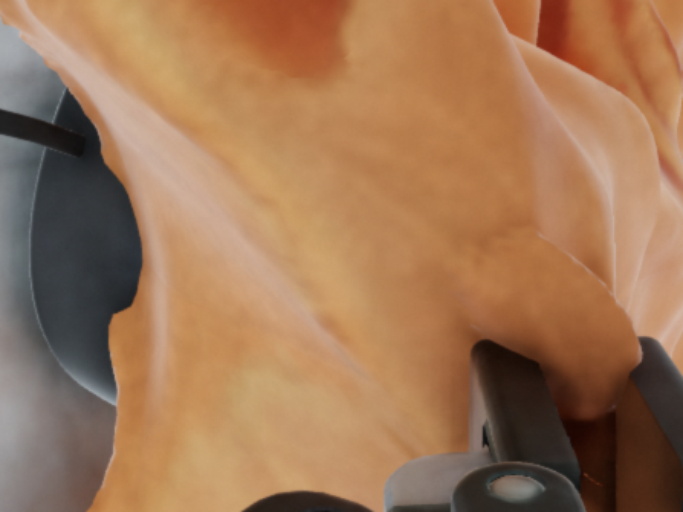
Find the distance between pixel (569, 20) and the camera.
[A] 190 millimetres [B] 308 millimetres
B

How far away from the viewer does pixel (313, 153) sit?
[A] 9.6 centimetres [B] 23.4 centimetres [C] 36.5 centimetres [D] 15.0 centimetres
D

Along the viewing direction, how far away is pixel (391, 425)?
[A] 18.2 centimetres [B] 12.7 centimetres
A

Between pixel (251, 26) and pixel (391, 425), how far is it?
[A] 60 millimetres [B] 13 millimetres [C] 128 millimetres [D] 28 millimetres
A

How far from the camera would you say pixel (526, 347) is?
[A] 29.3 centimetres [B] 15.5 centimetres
B

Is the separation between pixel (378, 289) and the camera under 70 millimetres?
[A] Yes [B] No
B

